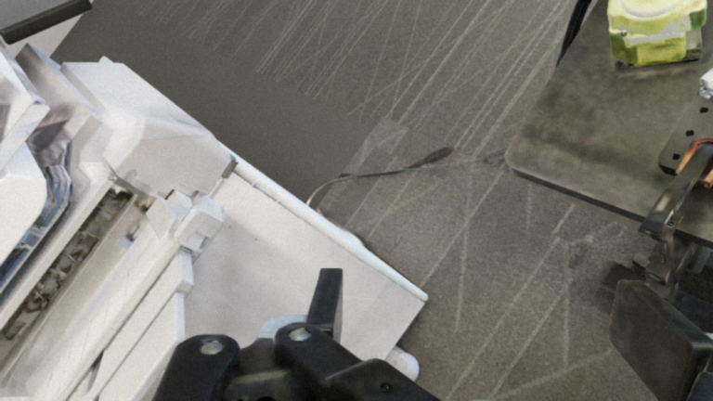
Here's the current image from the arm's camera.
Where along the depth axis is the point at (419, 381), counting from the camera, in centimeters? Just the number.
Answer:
126.0
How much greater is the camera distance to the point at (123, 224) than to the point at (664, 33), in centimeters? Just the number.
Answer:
28.1
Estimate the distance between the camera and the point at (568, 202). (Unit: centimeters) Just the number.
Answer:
125.6
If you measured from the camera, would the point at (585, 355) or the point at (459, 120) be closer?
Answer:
point at (585, 355)
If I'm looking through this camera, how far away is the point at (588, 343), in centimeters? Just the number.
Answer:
110.0
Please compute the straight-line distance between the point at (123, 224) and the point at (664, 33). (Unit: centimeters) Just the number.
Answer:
71.3
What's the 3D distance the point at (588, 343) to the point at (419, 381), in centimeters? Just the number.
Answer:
40.9
